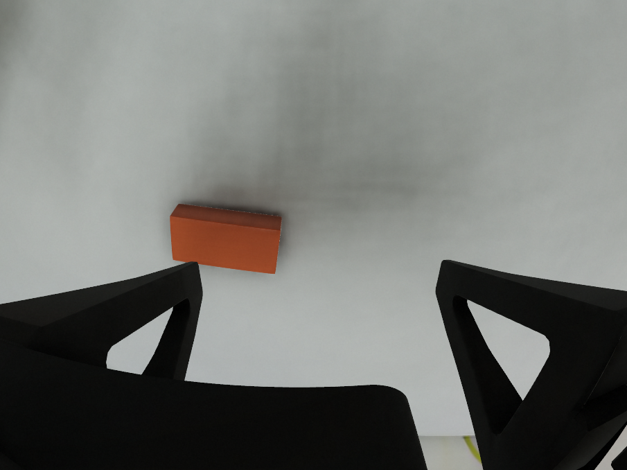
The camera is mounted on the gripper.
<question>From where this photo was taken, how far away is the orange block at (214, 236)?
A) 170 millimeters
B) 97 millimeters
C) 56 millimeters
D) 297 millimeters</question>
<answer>A</answer>
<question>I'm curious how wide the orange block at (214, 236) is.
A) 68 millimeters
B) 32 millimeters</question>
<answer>B</answer>
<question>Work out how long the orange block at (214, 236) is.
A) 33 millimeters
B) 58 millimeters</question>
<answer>B</answer>
